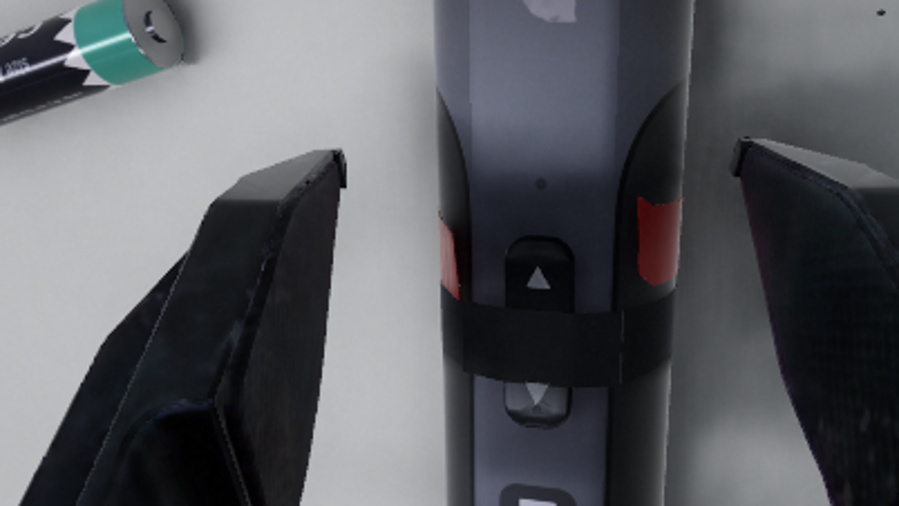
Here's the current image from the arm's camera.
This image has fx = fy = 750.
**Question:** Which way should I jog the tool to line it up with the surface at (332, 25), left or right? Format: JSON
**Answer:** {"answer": "left"}

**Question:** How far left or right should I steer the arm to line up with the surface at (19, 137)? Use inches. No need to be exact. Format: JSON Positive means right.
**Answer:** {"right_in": -4}

